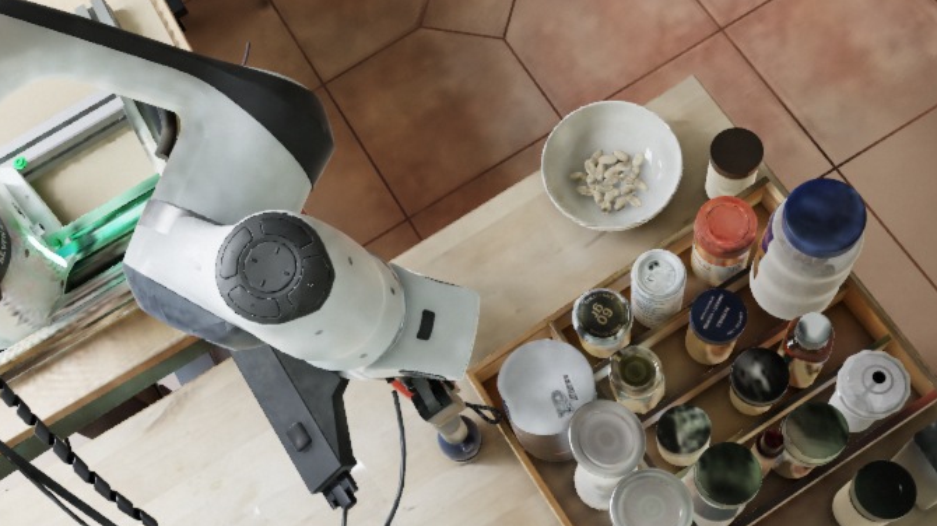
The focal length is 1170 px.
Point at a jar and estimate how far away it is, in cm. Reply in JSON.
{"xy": [821, 252], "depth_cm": 93.7}
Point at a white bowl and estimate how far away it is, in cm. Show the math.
Position in the image: (618, 129)
Edges: (541, 165), (682, 165)
Size in pixels = 682 - 541 = 141 px
Physical size ≈ 14.4 cm
Distance from the camera = focal length × physical size / size in pixels = 1170 × 14.4 / 141 = 119.5 cm
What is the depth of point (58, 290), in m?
1.318
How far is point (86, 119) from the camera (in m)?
1.394
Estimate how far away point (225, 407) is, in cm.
123.2
